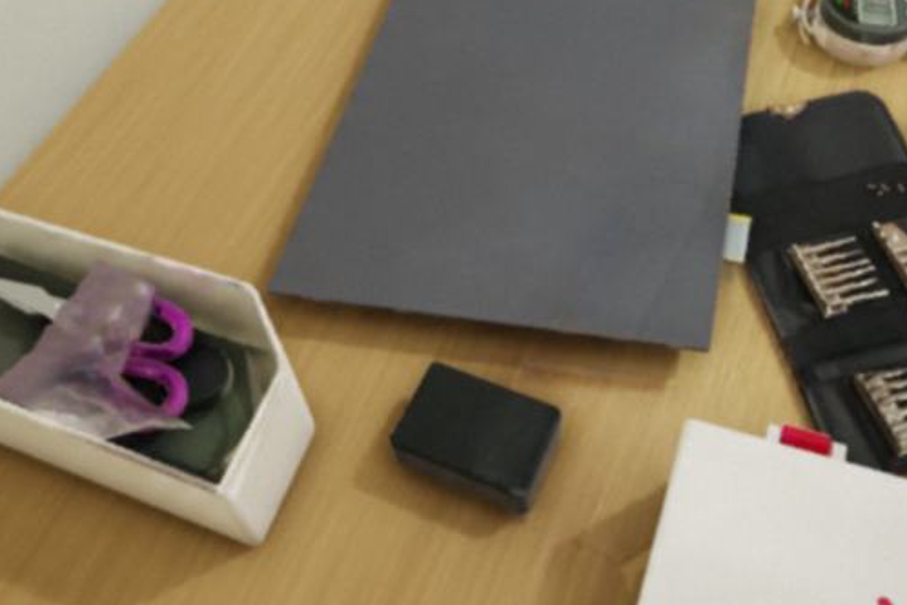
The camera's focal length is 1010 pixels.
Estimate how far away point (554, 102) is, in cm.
51.9
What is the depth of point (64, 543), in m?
0.411
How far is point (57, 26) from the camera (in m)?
0.531
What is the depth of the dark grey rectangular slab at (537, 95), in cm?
52.5
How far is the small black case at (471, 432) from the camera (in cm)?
41.9
